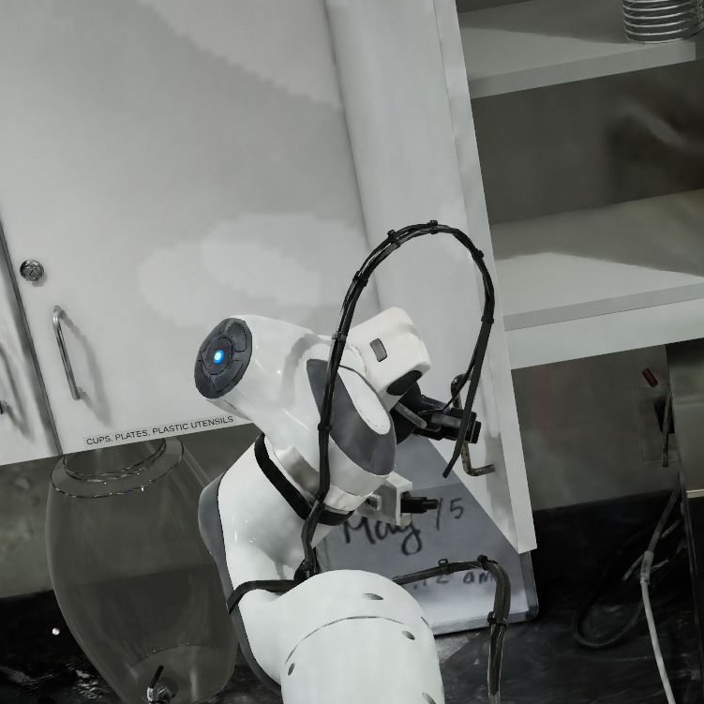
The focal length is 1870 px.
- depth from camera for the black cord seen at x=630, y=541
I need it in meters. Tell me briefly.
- 2.55 m or so.
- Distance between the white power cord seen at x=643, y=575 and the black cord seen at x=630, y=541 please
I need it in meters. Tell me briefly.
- Roughly 0.13 m in a straight line.
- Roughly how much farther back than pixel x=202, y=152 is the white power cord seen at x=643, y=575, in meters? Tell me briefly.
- About 0.43 m further away.
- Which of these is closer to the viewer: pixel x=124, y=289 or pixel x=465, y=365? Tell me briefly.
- Going with pixel x=465, y=365.
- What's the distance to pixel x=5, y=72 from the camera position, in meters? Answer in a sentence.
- It's roughly 1.95 m from the lens.
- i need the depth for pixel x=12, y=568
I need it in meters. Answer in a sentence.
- It's 2.57 m away.
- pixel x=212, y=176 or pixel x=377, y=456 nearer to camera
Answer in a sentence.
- Pixel x=377, y=456 sits closer.
